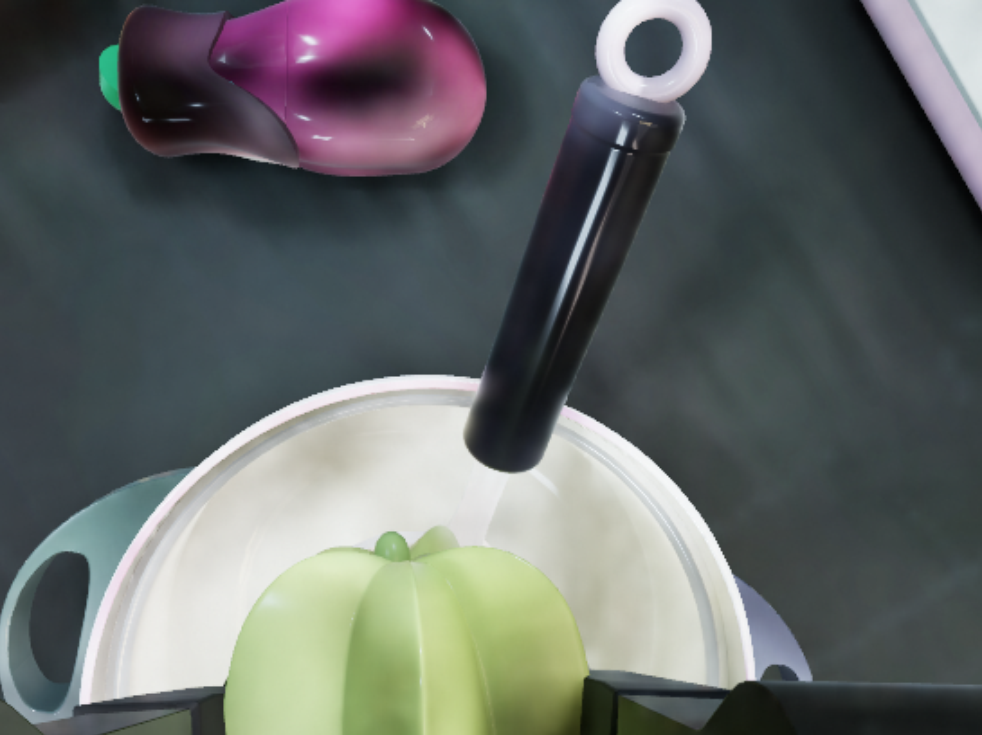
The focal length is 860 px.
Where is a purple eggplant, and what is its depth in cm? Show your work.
Pixel: (305, 69)
Endpoints: (100, 88), (486, 88)
Apparent size = 486 - 100 = 386 px
Actual size: about 7.6 cm
Distance = focal length * actual size / apparent size = 860 * 7.6 / 386 = 16.9 cm
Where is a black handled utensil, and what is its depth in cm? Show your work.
Pixel: (519, 413)
Endpoints: (524, 253), (614, 287)
Apparent size = sqrt((614 - 524)^2 + (287 - 253)^2) = 96 px
Actual size: about 1.3 cm
Distance = focal length * actual size / apparent size = 860 * 1.3 / 96 = 11.6 cm
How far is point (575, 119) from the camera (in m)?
0.105
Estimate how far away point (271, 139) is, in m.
0.166
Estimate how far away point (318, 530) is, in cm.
19.7
